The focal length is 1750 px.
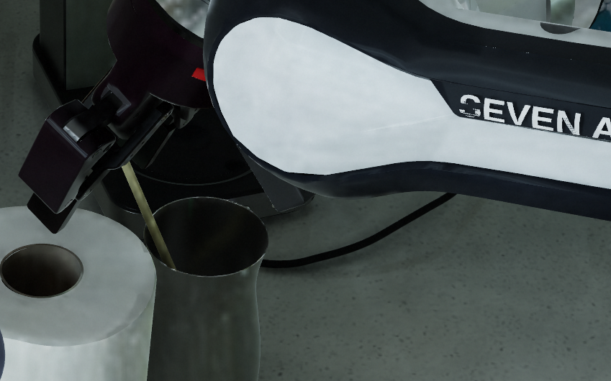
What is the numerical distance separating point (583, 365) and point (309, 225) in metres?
0.249

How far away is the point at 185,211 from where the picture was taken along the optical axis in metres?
1.163

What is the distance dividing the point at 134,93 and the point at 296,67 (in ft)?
0.704

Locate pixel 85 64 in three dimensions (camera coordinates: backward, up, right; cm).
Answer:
(-144.3, 10.4, -18.2)

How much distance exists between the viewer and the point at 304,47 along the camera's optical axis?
0.602m

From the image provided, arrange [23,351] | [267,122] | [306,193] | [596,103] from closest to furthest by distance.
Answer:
[596,103], [267,122], [306,193], [23,351]

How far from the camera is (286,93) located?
0.611 metres

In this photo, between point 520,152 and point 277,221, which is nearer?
point 520,152

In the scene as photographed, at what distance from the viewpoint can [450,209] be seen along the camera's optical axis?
56.41 inches

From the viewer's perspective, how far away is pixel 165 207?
3.781 feet

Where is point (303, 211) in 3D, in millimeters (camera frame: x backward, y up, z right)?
(-1414, -17, -2)

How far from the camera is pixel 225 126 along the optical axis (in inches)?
25.26

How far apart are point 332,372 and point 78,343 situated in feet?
1.391

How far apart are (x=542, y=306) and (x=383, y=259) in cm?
13.0

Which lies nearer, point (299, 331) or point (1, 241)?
point (1, 241)

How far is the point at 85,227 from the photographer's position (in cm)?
94.3

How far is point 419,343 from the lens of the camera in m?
1.302
